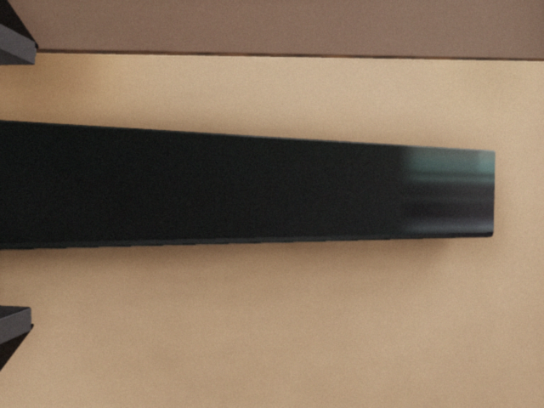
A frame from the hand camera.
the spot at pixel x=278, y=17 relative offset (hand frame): Right: 73mm; up: 70mm; forward: 73mm.
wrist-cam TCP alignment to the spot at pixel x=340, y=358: Right: 99mm; down: 73mm.
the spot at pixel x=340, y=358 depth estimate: 237mm.
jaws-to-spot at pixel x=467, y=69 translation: Right: 161mm; up: 58mm; forward: 124mm.
